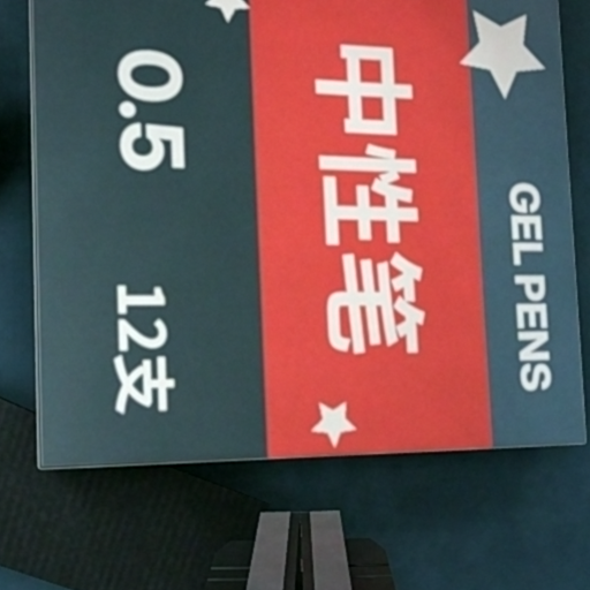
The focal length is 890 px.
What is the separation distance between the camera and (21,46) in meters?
0.17

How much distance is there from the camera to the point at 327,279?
155 mm

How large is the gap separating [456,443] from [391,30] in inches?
2.96

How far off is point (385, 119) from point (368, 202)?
0.052ft

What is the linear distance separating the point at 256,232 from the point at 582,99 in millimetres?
82

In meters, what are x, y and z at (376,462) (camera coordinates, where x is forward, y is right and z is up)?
(0.171, 0.016, -0.032)

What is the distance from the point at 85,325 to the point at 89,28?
50mm

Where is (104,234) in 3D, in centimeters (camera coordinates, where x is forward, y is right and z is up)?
(14.7, -3.1, 1.0)

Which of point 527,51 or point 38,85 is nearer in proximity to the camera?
point 38,85

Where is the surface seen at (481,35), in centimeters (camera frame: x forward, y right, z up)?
(16.8, 3.5, 4.8)

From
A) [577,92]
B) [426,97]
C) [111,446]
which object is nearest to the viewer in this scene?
[111,446]

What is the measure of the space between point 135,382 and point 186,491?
0.085 ft

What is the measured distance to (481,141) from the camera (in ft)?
0.54

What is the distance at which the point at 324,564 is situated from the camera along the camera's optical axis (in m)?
0.13

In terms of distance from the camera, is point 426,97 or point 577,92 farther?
point 577,92

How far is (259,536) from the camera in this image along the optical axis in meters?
0.14

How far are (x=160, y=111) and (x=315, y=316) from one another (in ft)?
0.14

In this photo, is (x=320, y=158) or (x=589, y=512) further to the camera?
(x=589, y=512)

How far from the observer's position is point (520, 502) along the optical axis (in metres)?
0.18

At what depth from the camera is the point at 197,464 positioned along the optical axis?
0.17 meters

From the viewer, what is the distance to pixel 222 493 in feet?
0.53

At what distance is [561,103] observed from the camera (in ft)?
0.56

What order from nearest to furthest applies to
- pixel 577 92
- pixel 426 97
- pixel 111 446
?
pixel 111 446 < pixel 426 97 < pixel 577 92
